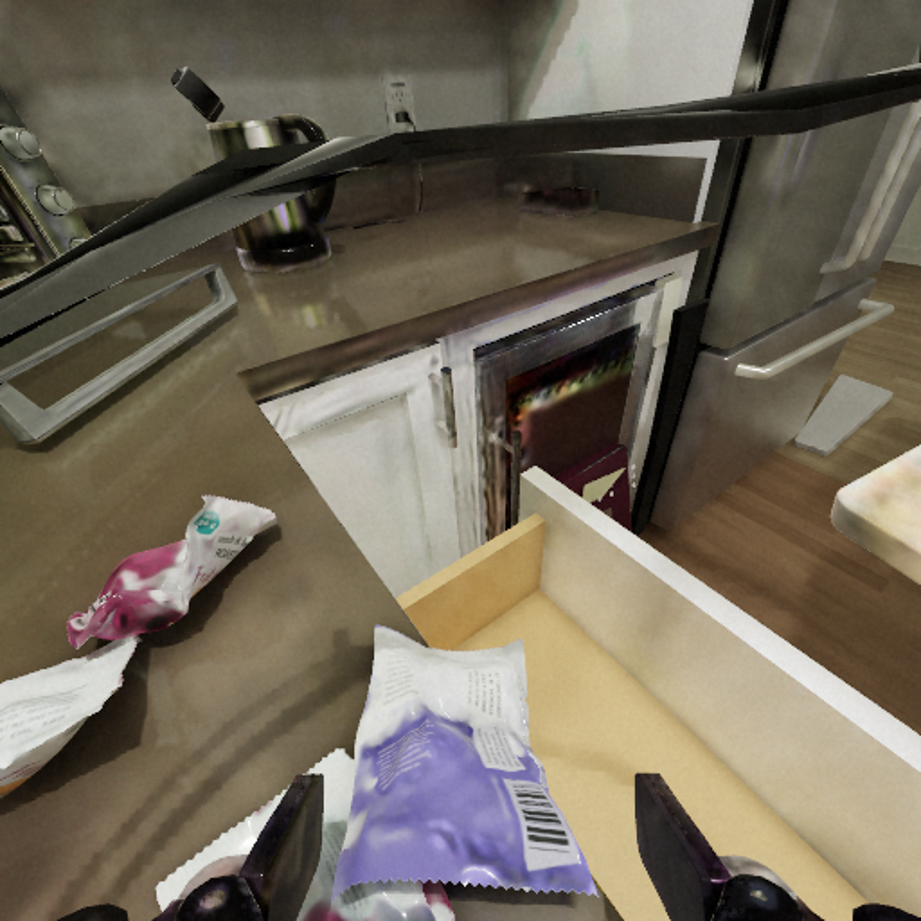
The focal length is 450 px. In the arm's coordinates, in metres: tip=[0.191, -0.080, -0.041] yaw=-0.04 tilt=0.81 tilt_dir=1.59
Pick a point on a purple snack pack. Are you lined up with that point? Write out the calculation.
Purple snack pack: at (486, 781)
Spot straight below the gripper: (478, 792)
Gap right in the picture ~ 0.003 m
Gap up in the picture ~ 0.003 m
Picture right, in the arm's axes = (cos(yaw), sin(yaw)) = (cos(-0.04), sin(-0.04)) = (0.999, -0.040)
Picture up, in the arm's axes = (-sin(yaw), cos(yaw)) = (0.040, 0.999)
Move = gap right * picture right + gap up * picture up = 0.003 * (0.999, -0.040) + 0.003 * (0.040, 0.999) = (0.003, 0.003) m
Target = tip + move = (0.191, -0.080) + (0.003, 0.003) = (0.194, -0.077) m
Distance to move = sqrt(0.003**2 + 0.003**2) = 0.004 m
Lined up (within 0.02 m)? 0.004 < 0.02, so yes
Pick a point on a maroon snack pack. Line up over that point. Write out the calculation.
Maroon snack pack: at (173, 581)
Spot straight below the gripper: (478, 792)
Gap right in the picture ~ -0.155 m
Gap up in the picture ~ 0.095 m
Picture right, in the arm's axes = (cos(yaw), sin(yaw)) = (cos(-0.04), sin(-0.04)) = (0.999, -0.040)
Picture up, in the arm's axes = (-sin(yaw), cos(yaw)) = (0.040, 0.999)
Move = gap right * picture right + gap up * picture up = -0.155 * (0.999, -0.040) + 0.095 * (0.040, 0.999) = (-0.151, 0.101) m
Target = tip + move = (0.191, -0.080) + (-0.151, 0.101) = (0.040, 0.021) m
Distance to move = sqrt((-0.151)**2 + 0.101**2) = 0.182 m
Lined up already (within 0.02 m)? 0.182 >= 0.02, so no
